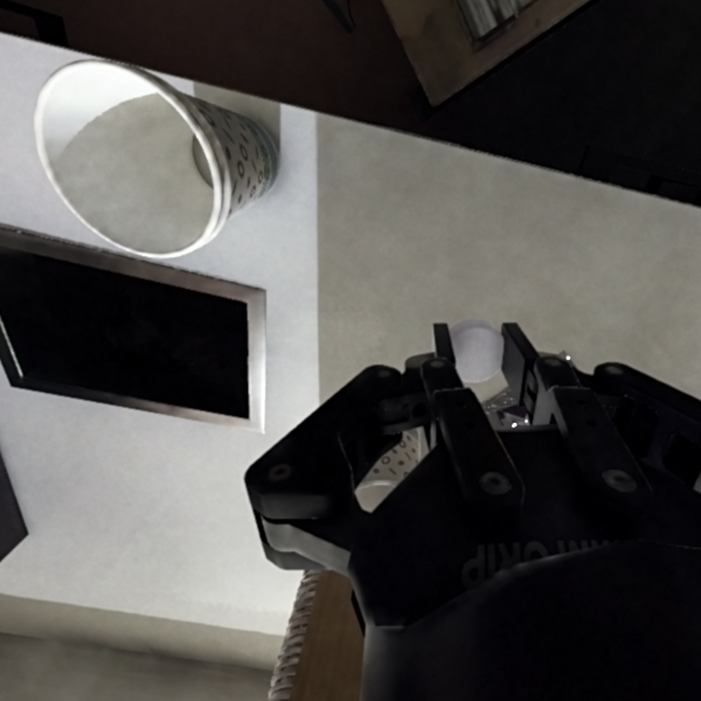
(1) Order the spot at (x=585, y=233) and the spot at (x=56, y=421) by distance to the camera: which is closest? Answer in JSON.
Solution: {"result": "spot at (x=585, y=233)"}
(2) Depth-wise, the spot at (x=630, y=327) or the spot at (x=323, y=603): which comes first? Answer in JSON.
Solution: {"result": "spot at (x=630, y=327)"}
(3) What is the distance between the camera and the spot at (x=455, y=286), in inches? Answer in JSON.
Solution: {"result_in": 12.6}
